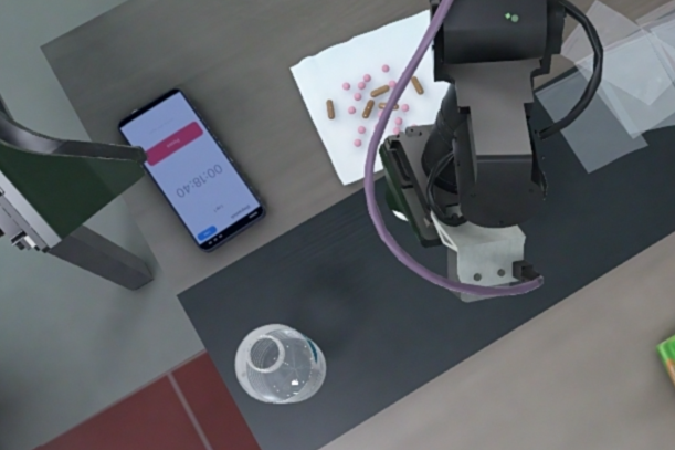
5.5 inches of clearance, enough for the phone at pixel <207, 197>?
yes
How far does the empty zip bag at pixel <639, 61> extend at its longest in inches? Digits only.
3.7
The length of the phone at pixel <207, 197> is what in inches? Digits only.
6.5
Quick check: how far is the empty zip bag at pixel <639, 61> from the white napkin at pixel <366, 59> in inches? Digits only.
11.1
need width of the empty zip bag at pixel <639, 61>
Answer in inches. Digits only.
2.5
